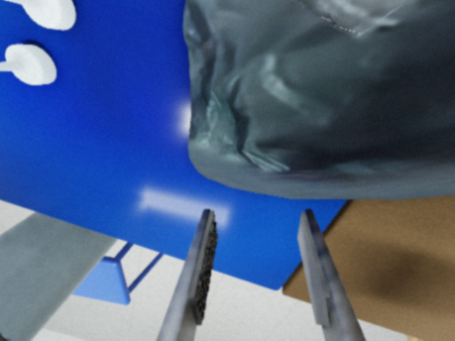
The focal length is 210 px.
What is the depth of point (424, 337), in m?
0.33
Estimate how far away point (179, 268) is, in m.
1.50
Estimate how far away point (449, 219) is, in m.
0.23
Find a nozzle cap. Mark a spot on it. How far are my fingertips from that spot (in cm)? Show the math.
Where the fingertips would meet: pixel (257, 224), depth ≈ 13.1 cm
Nozzle cap: pixel (31, 61), depth ≈ 18.0 cm
Ahead = object depth - fingertip depth = 18.0 - 13.1 = 4.9 cm
Right of the fingertips ≈ -19.5 cm
Down from the fingertips ≈ -12.6 cm
Total distance = √(ahead² + right² + down²) = √(4.9² + (-19.5)² + (-12.6)²) = 23.7 cm
